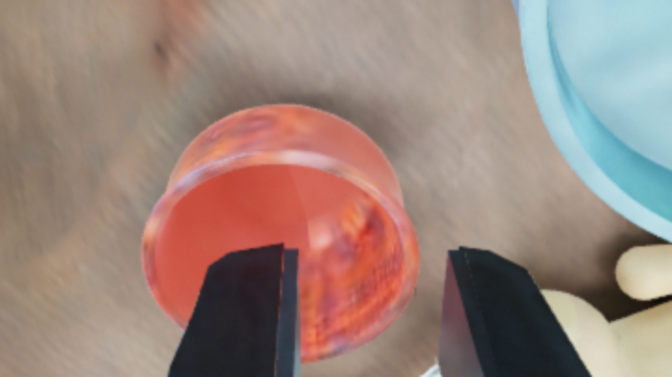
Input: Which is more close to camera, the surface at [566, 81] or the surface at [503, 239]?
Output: The surface at [566, 81].
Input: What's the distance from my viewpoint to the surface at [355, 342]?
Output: 6.7 inches.
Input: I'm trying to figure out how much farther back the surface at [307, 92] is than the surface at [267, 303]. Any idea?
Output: 1.4 inches.
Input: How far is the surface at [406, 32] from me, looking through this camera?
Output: 6.7 inches.
